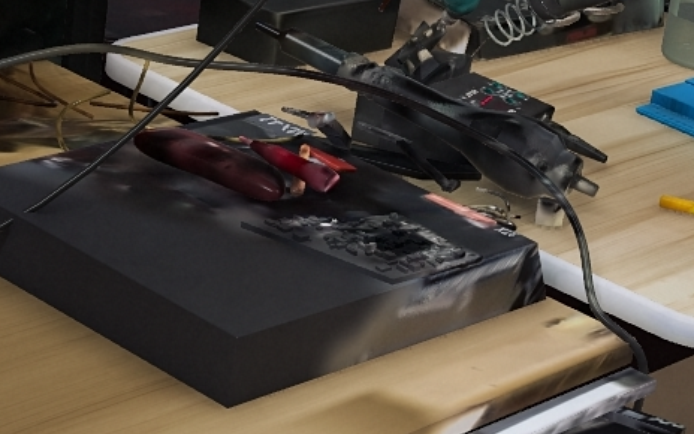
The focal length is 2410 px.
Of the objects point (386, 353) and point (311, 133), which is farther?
point (311, 133)

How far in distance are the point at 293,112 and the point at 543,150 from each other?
0.17 m

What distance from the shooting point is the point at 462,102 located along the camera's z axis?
166.4 cm

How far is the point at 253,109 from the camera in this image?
1.69m

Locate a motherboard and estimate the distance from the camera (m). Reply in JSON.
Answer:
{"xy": [395, 252], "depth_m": 1.484}

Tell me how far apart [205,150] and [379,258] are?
154 millimetres

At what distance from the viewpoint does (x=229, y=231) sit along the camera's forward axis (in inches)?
58.56

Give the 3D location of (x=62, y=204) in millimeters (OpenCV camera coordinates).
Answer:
(-177, -8, 1489)

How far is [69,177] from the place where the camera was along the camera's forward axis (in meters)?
1.53

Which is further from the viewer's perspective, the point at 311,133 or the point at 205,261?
the point at 311,133

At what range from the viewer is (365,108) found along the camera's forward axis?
1720mm

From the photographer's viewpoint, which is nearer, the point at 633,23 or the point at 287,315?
the point at 287,315

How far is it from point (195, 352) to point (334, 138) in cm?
29.8

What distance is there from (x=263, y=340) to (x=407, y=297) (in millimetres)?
123

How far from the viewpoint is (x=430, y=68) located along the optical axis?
5.670 ft

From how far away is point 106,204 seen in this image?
4.918 ft

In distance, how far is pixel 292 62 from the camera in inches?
73.20

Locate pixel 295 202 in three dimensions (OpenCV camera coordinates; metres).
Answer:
(-0.033, -0.009, 1.545)
